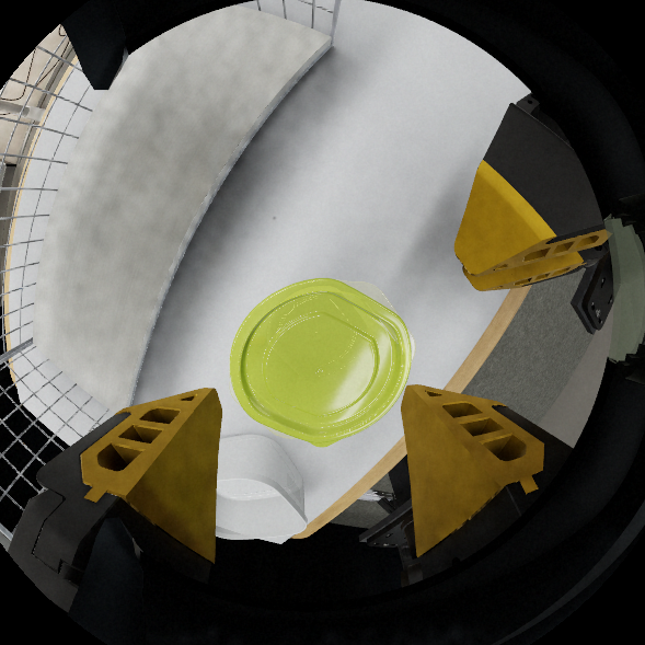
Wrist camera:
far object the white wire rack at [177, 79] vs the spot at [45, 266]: the spot at [45, 266]
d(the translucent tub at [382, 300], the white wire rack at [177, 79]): 21.4 centimetres
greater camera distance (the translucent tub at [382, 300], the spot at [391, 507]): the spot at [391, 507]
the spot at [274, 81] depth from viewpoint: 12.7 centimetres
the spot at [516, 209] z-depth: 6.3 centimetres
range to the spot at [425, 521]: 6.5 centimetres
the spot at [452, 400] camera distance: 7.7 centimetres
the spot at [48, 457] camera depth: 54.3 centimetres
